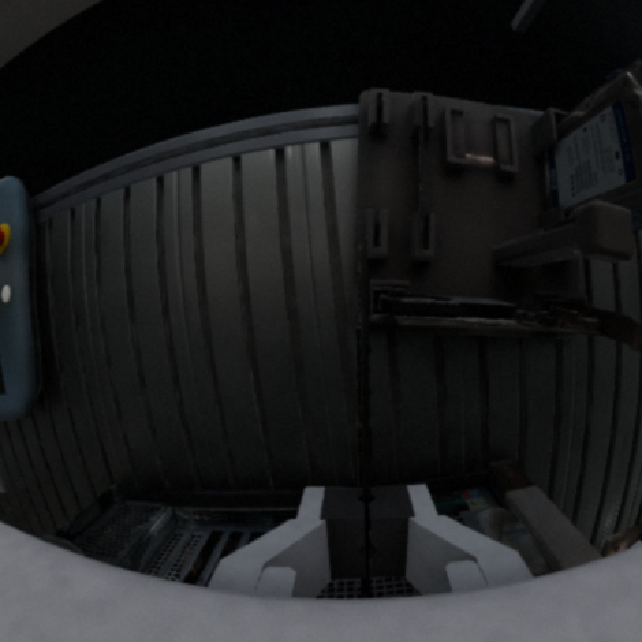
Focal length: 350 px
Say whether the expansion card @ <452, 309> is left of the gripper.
No.
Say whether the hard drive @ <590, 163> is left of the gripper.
No.
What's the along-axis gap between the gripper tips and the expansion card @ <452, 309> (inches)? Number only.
5.0
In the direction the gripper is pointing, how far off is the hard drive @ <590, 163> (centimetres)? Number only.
12.8
